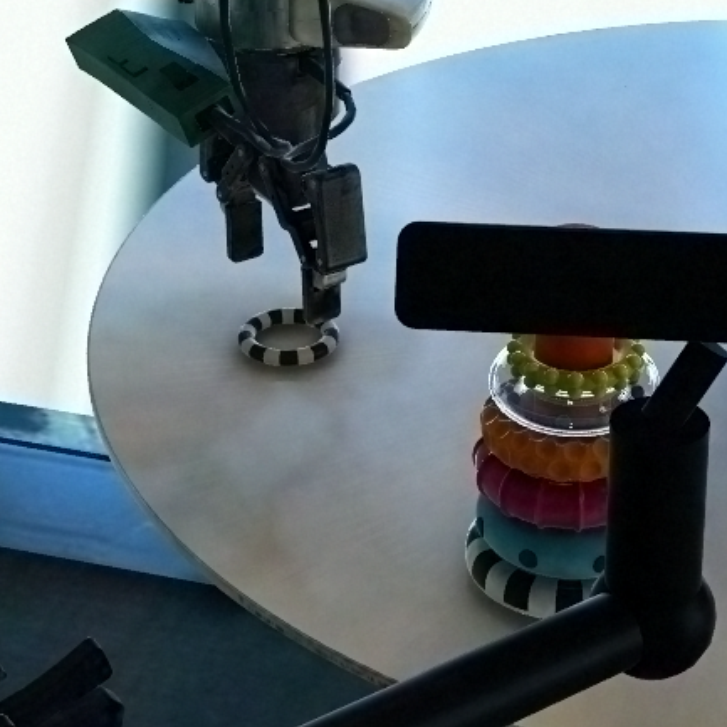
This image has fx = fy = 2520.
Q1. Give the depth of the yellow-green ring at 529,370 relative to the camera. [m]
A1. 1.22 m

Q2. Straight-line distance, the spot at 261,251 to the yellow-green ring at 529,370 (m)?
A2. 0.35 m

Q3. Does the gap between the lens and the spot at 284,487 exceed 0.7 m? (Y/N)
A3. Y

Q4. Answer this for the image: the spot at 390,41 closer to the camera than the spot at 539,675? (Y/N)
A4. N

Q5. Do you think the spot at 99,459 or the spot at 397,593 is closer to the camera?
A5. the spot at 397,593

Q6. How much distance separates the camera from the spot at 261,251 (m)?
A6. 1.53 m

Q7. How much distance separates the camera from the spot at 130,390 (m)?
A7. 1.48 m

